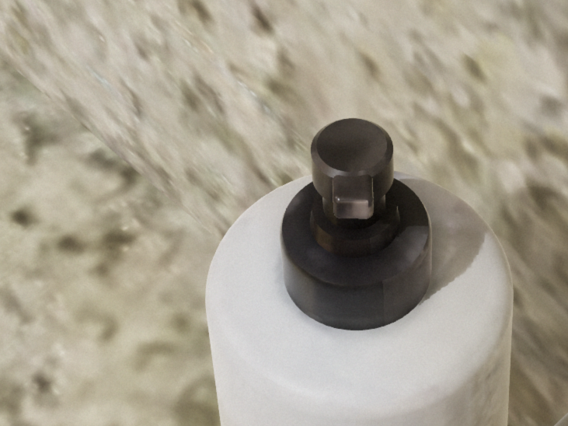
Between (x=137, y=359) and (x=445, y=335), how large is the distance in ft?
0.75

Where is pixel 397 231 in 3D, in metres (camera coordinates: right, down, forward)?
(0.021, 0.003, 0.428)

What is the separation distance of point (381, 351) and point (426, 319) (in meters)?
0.01

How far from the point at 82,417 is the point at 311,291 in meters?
0.22

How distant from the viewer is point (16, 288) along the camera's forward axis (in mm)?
669

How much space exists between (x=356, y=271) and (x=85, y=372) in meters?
0.24

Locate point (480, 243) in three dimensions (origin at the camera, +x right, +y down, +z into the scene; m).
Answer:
(0.037, 0.006, 0.447)

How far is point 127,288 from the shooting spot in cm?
66.7

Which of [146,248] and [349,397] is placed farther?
[146,248]

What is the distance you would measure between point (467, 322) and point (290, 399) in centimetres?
3.6

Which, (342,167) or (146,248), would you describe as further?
(146,248)

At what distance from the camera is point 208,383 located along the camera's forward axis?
0.65 meters

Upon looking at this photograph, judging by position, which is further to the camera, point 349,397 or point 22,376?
point 22,376

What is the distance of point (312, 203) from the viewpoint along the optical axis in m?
0.43

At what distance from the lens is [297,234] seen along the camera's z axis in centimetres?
43.0

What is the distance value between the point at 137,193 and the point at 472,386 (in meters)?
0.27

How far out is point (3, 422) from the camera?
0.64 m

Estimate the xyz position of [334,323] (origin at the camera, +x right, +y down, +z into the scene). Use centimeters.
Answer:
(0.9, 2.0, 43.3)

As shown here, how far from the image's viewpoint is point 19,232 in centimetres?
68.2

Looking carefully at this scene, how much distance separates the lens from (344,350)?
16.98 inches

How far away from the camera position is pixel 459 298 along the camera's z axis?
438 mm
